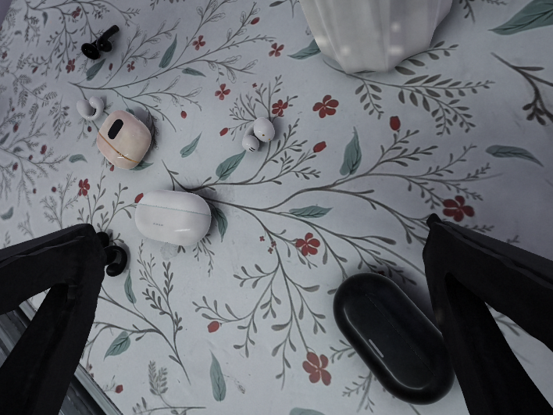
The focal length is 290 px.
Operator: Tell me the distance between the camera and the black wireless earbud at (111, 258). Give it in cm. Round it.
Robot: 25 centimeters
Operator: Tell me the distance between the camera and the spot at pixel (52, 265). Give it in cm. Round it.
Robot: 6 centimeters
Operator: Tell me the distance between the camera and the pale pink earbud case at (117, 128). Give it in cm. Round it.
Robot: 25 centimeters
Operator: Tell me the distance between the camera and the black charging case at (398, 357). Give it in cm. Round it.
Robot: 14 centimeters
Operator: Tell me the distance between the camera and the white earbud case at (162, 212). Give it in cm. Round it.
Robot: 21 centimeters
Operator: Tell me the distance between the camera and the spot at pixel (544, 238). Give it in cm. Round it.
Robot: 14 centimeters
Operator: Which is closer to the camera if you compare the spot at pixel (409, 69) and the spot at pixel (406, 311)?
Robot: The spot at pixel (406, 311)
